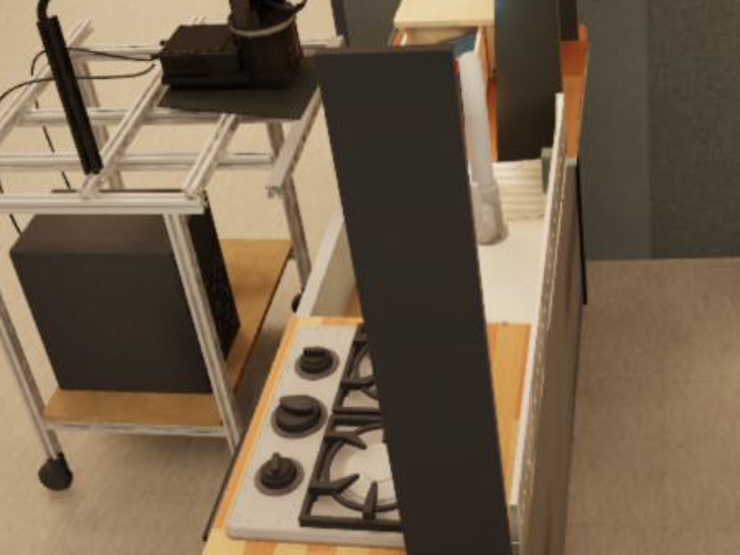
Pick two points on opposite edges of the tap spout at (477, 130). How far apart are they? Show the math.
True size ~ 16.4 cm
Opposite edges: (469, 51), (483, 190)
Size in the image = sqrt((483 - 469)**2 + (190 - 51)**2) = 140 px
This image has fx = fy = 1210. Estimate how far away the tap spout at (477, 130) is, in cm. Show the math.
Distance from the camera = focal length * true size / size in the image = 1210 * 16.4 / 140 = 141.7 cm
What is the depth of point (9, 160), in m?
1.696
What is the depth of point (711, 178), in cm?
212.5
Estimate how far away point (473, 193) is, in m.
1.363
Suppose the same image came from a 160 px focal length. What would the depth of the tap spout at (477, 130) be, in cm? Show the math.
Distance from the camera = focal length * true size / size in the image = 160 * 16.4 / 140 = 18.7 cm
